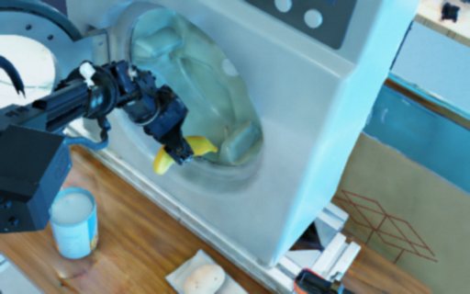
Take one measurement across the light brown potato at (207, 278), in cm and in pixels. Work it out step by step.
Physical size ~ 5.1 cm
Edges: (187, 278), (224, 278)
Size in pixels = 224 - 187 = 37 px
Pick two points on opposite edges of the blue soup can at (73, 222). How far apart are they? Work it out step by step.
Physical size ~ 10.1 cm
Edges: (70, 187), (77, 257)
Size in pixels = sqrt((77 - 70)**2 + (257 - 187)**2) = 70 px
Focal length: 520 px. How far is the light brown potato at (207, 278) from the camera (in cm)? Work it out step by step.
Distance from the camera = focal length * physical size / size in pixels = 520 * 5.1 / 37 = 71.7 cm
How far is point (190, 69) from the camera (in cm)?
78.7
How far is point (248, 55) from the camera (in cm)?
50.9
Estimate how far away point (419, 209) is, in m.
0.745
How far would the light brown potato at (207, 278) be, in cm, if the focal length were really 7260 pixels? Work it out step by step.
Distance from the camera = focal length * physical size / size in pixels = 7260 * 5.1 / 37 = 1000.7 cm
